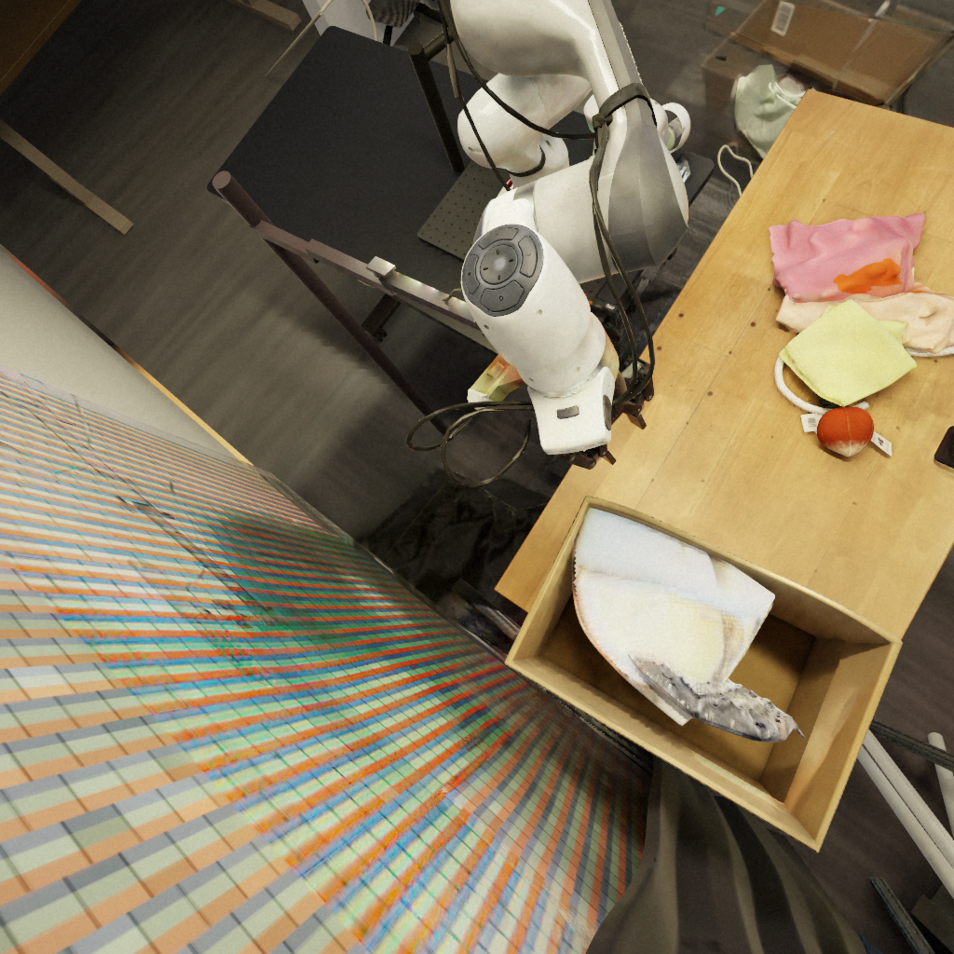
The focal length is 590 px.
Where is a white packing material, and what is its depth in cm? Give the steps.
Pixel: (661, 582)
Edge pixels: (658, 707), (724, 561)
Apparent size = √((724 − 658)² + (707 − 561)²) = 160 px
Physical size ≈ 20.1 cm
Depth = focal length × physical size / apparent size = 590 × 20.1 / 160 = 74.1 cm
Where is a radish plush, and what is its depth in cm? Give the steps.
Pixel: (857, 426)
Edge pixels: (840, 453), (854, 407)
Apparent size = √((854 − 840)² + (453 − 407)²) = 48 px
Physical size ≈ 7.9 cm
Depth = focal length × physical size / apparent size = 590 × 7.9 / 48 = 97.1 cm
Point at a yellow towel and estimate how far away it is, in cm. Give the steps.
Pixel: (843, 353)
Edge pixels: (813, 390), (889, 320)
Apparent size = √((889 − 813)² + (390 − 320)²) = 103 px
Physical size ≈ 16.9 cm
Depth = focal length × physical size / apparent size = 590 × 16.9 / 103 = 96.8 cm
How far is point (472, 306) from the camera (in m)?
0.462
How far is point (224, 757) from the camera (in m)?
0.573
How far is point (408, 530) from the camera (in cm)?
209.9
